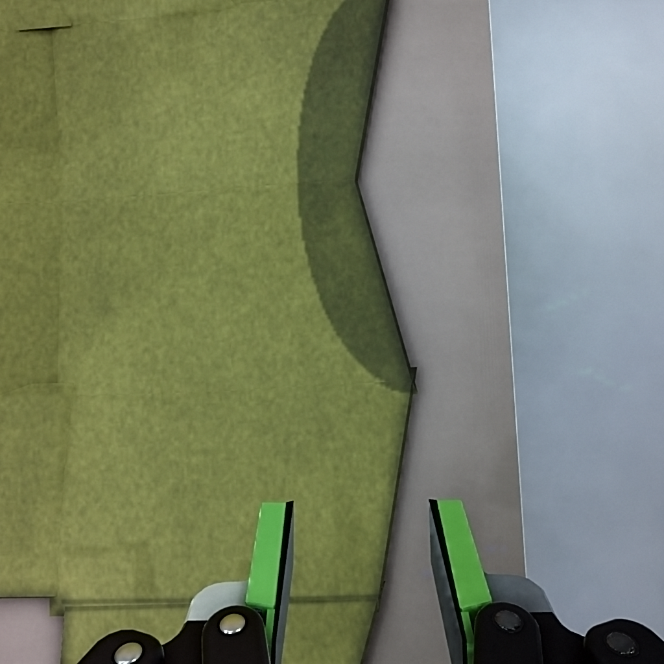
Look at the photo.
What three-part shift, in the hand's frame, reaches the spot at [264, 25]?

3.8 cm to the left, 14.5 cm up and 13.7 cm forward in the hand's frame.

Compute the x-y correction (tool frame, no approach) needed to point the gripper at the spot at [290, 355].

2.5 cm to the left and 1.9 cm up in the tool frame.

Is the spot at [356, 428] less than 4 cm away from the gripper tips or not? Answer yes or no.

no

